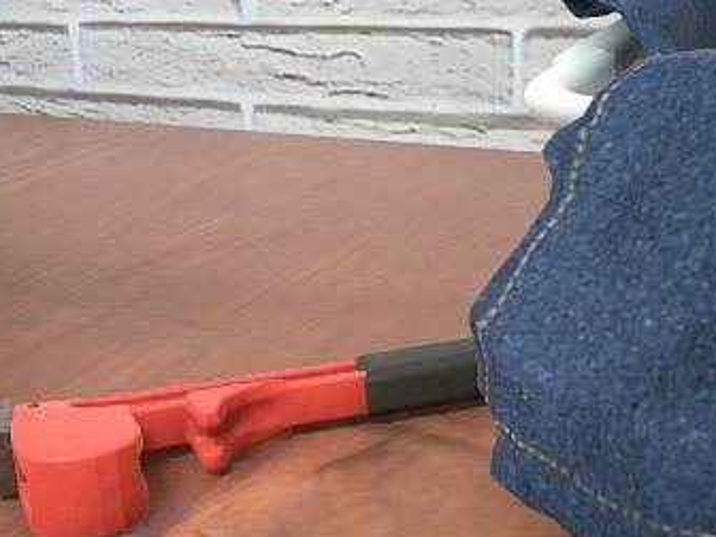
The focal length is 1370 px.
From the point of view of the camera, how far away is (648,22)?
369mm

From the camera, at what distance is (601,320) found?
11.61 inches

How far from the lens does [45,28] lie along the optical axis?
925 millimetres

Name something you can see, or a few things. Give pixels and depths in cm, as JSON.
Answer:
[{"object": "red pipe wrench", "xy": [54, 465], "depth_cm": 35.0}]

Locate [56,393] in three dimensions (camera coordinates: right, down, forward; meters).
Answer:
(-0.102, 0.042, 0.459)

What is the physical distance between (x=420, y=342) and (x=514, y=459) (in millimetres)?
183

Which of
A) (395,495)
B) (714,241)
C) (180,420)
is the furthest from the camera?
(180,420)

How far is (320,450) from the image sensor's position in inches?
15.92

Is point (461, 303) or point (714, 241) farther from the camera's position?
point (461, 303)

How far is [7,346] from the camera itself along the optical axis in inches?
19.91

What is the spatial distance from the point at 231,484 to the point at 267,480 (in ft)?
0.034

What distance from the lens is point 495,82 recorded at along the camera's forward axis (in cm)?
75.3

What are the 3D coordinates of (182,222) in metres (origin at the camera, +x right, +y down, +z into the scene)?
(-0.084, -0.022, 0.654)

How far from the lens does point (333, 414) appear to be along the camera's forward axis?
0.415 metres

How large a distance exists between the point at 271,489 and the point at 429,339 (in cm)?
12.0

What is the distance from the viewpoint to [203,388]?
0.417m

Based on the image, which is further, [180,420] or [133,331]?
[133,331]

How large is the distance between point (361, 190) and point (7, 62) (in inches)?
14.88
